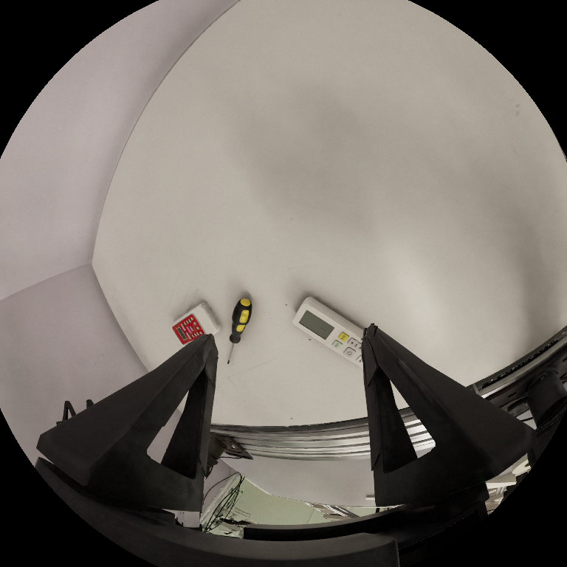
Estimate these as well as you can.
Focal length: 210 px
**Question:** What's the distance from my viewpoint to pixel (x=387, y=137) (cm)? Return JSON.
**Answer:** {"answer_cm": 15.7}

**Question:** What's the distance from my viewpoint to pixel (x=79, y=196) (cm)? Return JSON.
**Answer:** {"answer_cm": 34.1}

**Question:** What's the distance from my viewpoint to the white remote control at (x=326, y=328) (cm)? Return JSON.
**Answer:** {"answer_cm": 23.6}

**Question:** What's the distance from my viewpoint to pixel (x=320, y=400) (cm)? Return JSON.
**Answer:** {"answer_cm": 30.7}

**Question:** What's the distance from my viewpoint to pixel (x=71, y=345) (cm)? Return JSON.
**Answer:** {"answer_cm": 43.7}

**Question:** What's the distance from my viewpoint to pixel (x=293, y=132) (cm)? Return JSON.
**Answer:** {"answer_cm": 19.3}

